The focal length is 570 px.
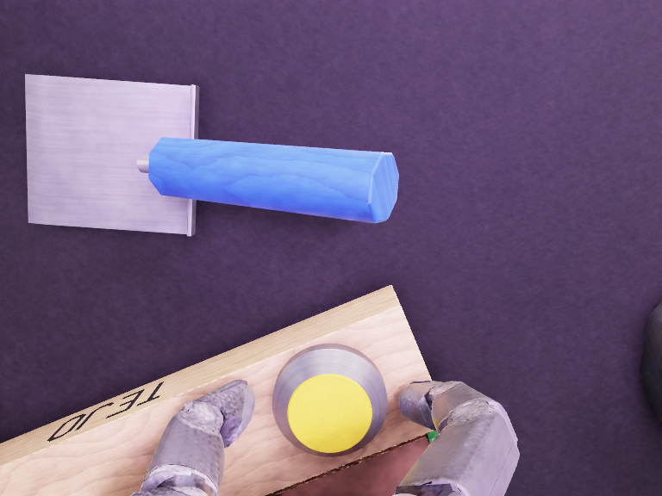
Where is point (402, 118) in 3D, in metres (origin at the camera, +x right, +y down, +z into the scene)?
(0.030, -0.054, 0.237)

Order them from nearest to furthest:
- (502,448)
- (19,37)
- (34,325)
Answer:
1. (502,448)
2. (19,37)
3. (34,325)

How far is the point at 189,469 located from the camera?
162mm

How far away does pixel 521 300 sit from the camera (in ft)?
0.821

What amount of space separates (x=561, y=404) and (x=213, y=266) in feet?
0.557

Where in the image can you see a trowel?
(109, 180)

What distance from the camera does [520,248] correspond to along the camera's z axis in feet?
0.807

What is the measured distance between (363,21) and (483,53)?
0.051 m

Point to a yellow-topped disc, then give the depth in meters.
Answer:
(340, 419), 0.206 meters

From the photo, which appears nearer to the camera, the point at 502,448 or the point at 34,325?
the point at 502,448

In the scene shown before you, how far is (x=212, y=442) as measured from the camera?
0.176 meters

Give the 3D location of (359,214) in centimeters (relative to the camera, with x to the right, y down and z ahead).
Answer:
(0.8, -0.9, 15.2)

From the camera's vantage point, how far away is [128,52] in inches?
9.15

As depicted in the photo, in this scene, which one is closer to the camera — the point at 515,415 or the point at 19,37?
the point at 19,37

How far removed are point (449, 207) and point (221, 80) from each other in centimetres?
11.0

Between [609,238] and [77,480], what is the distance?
245mm

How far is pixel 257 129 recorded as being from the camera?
0.238 m

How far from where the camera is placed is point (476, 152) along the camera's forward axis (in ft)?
0.784

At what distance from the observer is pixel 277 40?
23.1 centimetres
